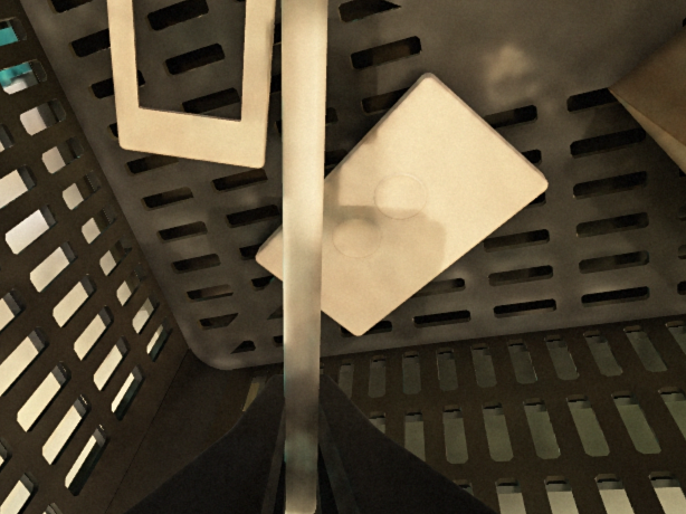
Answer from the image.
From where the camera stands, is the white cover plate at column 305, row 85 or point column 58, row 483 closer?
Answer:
The white cover plate at column 305, row 85.
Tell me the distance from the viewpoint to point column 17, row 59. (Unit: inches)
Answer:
8.5 in.
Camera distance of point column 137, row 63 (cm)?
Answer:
23.5 cm.
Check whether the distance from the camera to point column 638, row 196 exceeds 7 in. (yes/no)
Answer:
Yes.
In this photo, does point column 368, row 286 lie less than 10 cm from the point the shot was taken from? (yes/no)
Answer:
No.
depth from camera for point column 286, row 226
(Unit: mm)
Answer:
86 mm.
